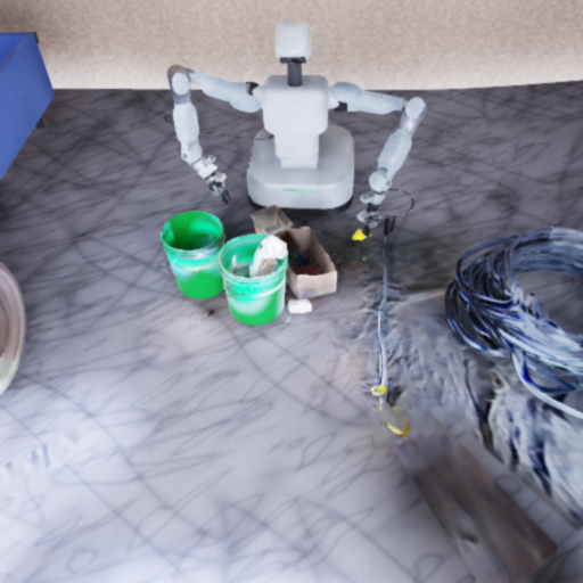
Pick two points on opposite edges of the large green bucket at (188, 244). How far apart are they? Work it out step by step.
Physical size: about 41.6 cm
Edges: (193, 211), (193, 298)
Size in the image = 298 - 211 = 87 px
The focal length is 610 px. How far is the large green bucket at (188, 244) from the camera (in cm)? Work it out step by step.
Distance = focal length * physical size / size in the image = 610 * 41.6 / 87 = 291.7 cm
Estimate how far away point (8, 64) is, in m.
2.859
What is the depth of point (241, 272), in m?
2.908
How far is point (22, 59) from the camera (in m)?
2.982
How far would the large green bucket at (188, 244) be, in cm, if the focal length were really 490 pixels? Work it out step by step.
Distance = focal length * physical size / size in the image = 490 * 41.6 / 87 = 234.3 cm
